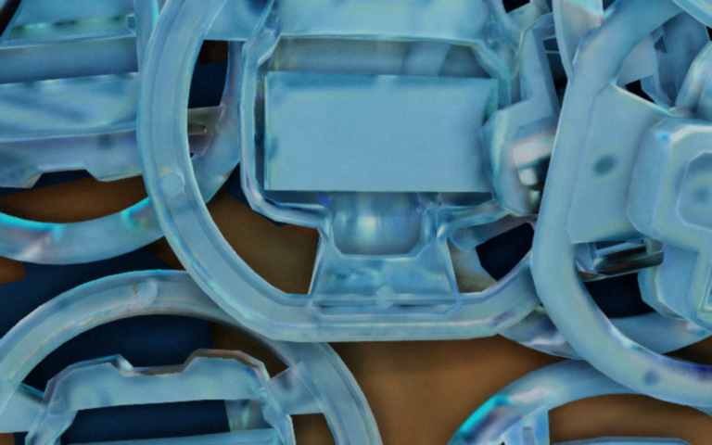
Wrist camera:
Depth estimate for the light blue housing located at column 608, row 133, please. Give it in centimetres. 17.4
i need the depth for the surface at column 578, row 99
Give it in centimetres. 17.4
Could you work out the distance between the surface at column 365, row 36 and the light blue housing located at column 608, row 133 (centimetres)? 5.9
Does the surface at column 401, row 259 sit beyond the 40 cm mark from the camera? No.
